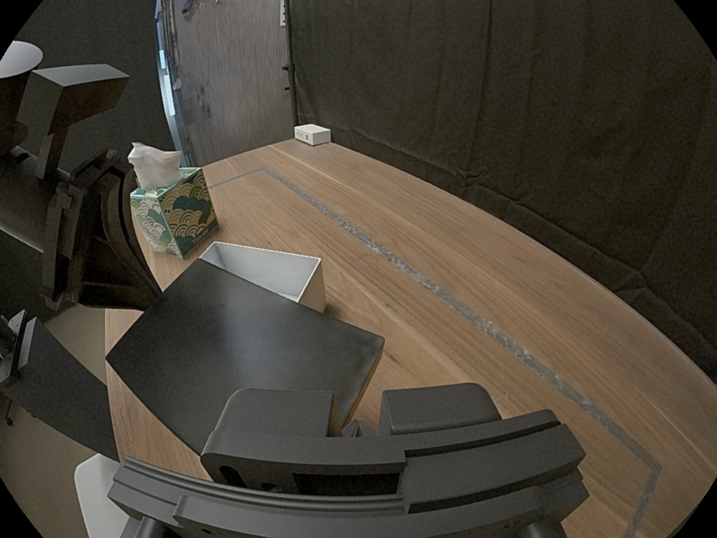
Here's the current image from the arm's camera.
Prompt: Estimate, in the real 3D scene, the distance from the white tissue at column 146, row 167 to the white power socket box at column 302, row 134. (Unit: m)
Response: 0.638

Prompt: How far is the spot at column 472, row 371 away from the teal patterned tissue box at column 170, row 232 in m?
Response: 0.501

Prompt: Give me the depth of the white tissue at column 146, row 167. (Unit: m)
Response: 0.360

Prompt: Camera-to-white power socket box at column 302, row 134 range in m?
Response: 0.902

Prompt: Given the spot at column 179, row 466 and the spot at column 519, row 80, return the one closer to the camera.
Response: spot at column 179, row 466

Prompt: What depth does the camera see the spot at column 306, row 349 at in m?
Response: 0.159

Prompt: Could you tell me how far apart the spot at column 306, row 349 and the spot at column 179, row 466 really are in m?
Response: 0.227

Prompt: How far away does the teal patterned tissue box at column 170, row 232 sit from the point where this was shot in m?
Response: 0.413

